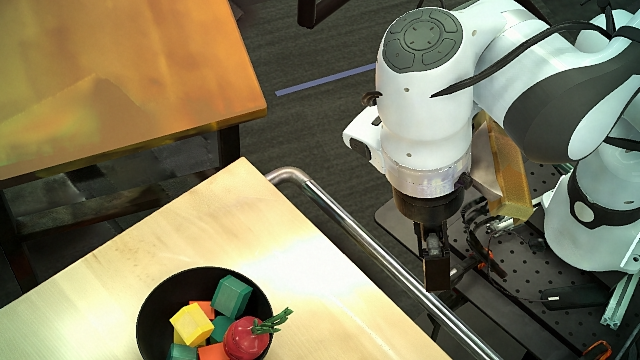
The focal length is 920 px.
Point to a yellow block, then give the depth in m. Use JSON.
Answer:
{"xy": [189, 325], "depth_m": 1.129}

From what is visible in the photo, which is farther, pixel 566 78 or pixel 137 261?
pixel 137 261

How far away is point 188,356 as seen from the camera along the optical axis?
1.14 meters

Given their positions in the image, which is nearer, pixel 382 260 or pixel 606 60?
pixel 606 60

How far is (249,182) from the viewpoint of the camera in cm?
135.6

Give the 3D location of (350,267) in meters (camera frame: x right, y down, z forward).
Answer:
(0.042, 0.121, 1.275)

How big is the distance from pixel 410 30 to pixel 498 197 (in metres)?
0.20

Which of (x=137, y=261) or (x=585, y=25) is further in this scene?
(x=137, y=261)

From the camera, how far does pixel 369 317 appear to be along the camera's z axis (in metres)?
1.23

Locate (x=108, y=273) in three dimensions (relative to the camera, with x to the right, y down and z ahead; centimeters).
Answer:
(-28.8, 12.7, 125.4)

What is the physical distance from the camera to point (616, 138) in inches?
48.67

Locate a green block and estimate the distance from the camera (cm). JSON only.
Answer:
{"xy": [226, 299], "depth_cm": 116.7}

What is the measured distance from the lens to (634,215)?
131.3cm

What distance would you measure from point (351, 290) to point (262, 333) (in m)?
0.20

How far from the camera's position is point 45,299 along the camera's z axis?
48.27 inches

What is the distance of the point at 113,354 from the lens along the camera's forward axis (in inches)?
46.54

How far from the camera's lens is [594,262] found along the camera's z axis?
4.570 feet

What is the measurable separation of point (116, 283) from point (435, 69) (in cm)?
64.8

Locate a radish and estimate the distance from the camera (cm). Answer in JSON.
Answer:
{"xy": [241, 340], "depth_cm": 110.7}

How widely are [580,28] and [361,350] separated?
22.06 inches
